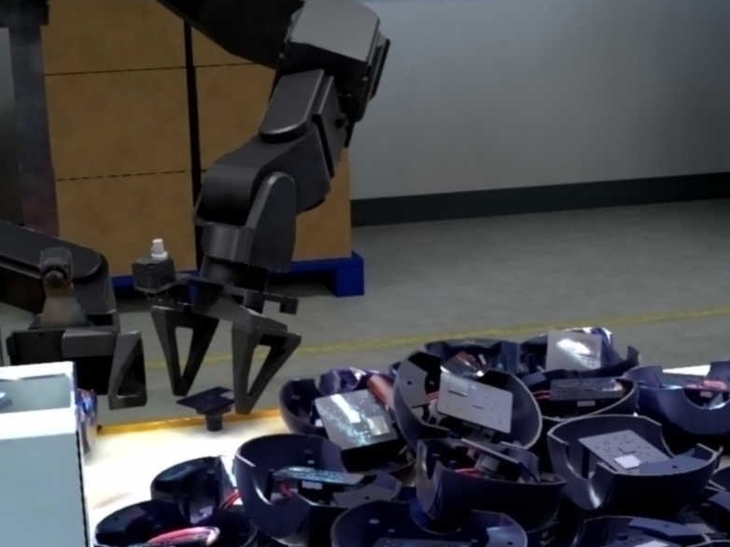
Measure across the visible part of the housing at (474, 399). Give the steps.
Real size: about 10.4 cm
Edge pixels: (383, 401), (534, 399)
Size in the image = sqrt((534 - 383)^2 + (401 - 399)^2) = 151 px
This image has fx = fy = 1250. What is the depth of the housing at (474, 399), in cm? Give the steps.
Depth = focal length * real size / size in the image = 1250 * 10.4 / 151 = 86.1 cm
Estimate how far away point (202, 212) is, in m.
1.06
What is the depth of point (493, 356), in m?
1.02
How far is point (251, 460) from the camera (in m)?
0.80
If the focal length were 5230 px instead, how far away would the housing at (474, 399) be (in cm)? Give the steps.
Depth = focal length * real size / size in the image = 5230 * 10.4 / 151 = 360.2 cm
